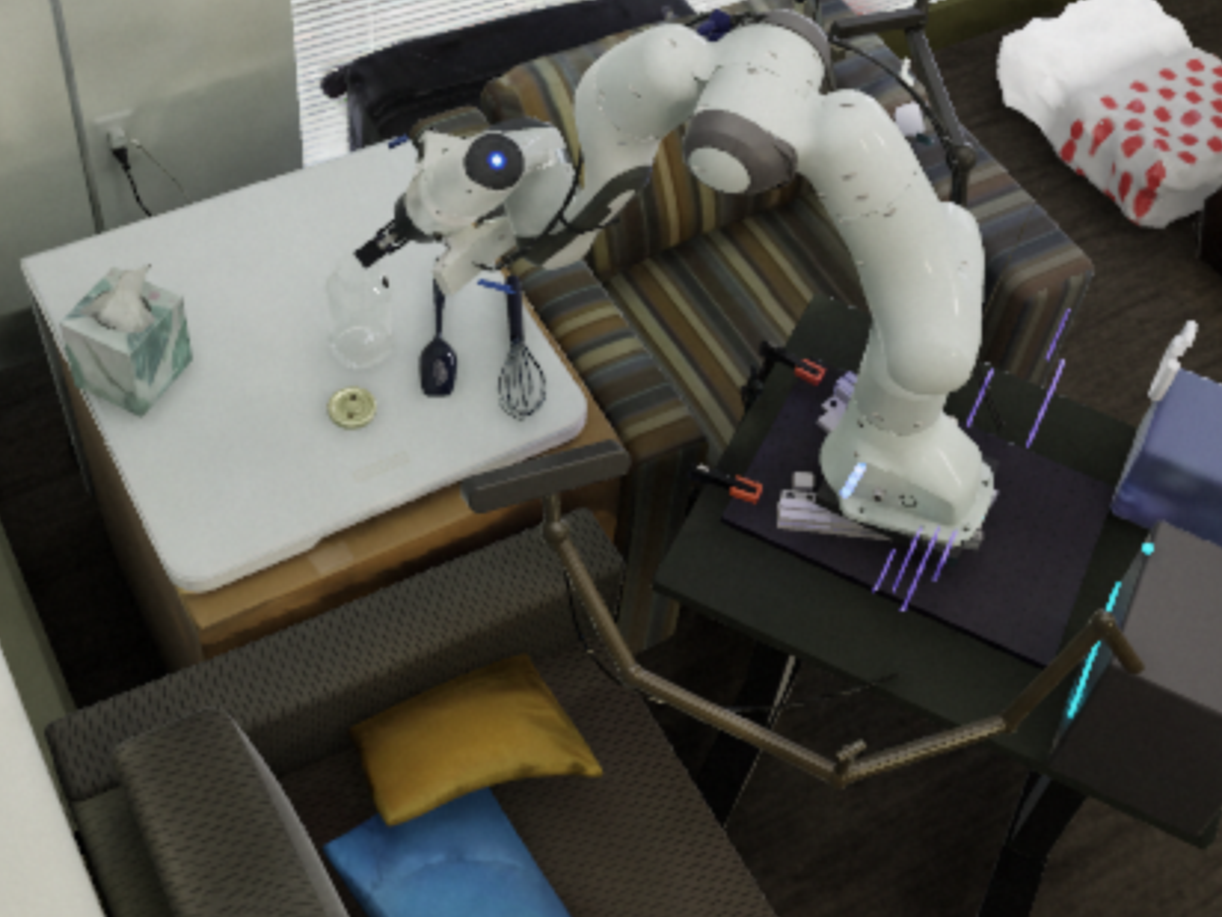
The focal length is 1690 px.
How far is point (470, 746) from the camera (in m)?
2.084
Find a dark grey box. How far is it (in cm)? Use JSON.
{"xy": [1208, 654], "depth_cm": 182.2}
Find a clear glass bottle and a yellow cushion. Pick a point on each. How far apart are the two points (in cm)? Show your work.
Clear glass bottle: pixel (351, 321), depth ~ 225.0 cm
Yellow cushion: pixel (511, 719), depth ~ 212.9 cm
Gap across the image ~ 54.8 cm
Depth gap = 225.0 - 212.9 = 12.1 cm
Straight-line distance = sqrt(gap across the image**2 + depth gap**2) = sqrt(54.8**2 + 12.1**2) = 56.1 cm
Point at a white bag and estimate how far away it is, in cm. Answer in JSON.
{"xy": [1176, 135], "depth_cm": 357.9}
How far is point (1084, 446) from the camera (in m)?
2.309
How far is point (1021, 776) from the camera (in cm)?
279.6
